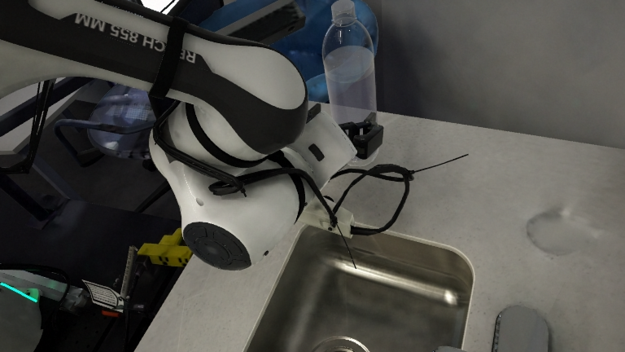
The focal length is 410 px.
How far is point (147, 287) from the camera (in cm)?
80.2
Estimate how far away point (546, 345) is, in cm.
49.1
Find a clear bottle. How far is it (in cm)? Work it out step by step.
Position in the image: (342, 47)
Opposite edges: (324, 70), (375, 68)
Apparent span = √((375 − 324)² + (70 − 68)²) = 51 px
Real span ≈ 7.1 cm
Depth = focal length × real span ÷ apparent span = 410 × 7.1 ÷ 51 = 57.1 cm
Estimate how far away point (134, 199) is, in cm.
193.3
